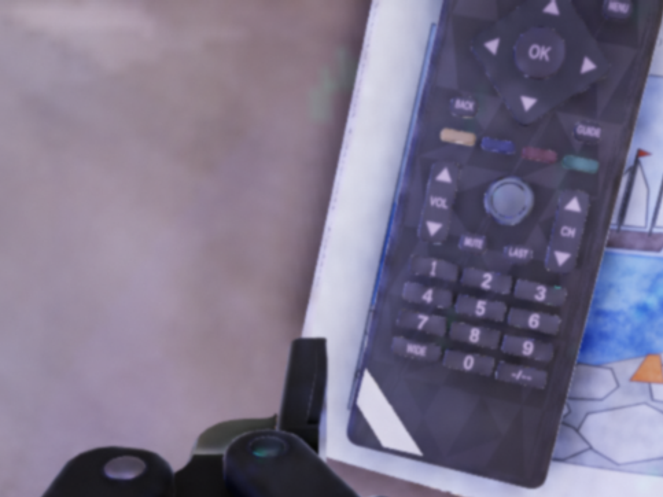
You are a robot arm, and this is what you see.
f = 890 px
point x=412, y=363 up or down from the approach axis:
down
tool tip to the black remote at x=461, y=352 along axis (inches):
2.3
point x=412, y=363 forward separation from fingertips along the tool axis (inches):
2.4
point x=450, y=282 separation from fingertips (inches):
2.6
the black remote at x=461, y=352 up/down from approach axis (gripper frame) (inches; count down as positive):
0.9
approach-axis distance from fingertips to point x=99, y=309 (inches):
3.7
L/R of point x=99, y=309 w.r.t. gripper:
left
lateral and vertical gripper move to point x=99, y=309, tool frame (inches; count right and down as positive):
-4.1, 1.0
